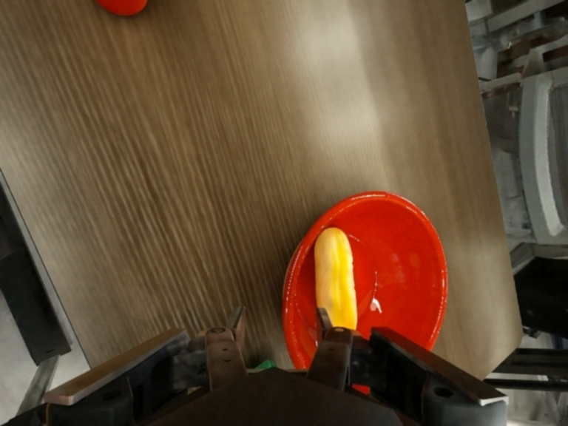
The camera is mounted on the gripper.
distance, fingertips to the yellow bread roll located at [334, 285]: 7.9 centimeters
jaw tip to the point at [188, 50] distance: 19.4 centimeters
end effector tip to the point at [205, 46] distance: 19.7 centimeters
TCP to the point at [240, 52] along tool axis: 5.8 centimeters
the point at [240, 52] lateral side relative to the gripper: left
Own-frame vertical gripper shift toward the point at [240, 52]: up
